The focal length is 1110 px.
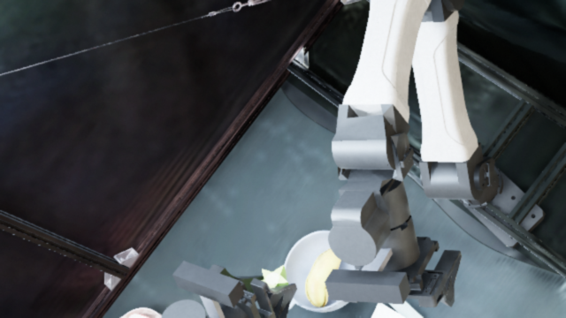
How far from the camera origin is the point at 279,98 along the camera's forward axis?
1807mm

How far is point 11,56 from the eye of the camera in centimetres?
144.2

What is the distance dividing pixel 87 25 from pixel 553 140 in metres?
0.667

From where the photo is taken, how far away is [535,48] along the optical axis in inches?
65.43

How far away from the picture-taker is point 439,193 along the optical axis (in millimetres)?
1475

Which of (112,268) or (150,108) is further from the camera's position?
(112,268)

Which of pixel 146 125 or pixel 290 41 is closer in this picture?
pixel 146 125

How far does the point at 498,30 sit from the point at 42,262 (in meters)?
0.776

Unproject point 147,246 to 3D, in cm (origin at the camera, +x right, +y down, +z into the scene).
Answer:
(-22.1, 14.2, 180.7)

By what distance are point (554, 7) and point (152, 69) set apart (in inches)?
23.07

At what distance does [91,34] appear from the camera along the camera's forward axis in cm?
151.5

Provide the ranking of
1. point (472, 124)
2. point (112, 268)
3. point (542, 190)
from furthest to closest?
point (112, 268), point (472, 124), point (542, 190)

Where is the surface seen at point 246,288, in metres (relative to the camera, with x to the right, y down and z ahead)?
(-0.048, 0.169, 1.445)

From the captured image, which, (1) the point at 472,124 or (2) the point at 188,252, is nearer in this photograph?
(1) the point at 472,124

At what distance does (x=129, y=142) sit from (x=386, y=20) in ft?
1.817

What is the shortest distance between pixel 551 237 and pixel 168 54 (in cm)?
60.7

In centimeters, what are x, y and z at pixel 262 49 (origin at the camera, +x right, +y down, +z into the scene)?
(-3.3, -17.6, 177.2)

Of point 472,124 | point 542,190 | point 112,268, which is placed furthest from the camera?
point 112,268

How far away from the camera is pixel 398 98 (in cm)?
123.6

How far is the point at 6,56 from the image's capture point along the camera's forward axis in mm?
1437

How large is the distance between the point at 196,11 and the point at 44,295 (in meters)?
0.508

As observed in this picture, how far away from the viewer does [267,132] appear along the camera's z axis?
70.68 inches

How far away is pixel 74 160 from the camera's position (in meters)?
1.623
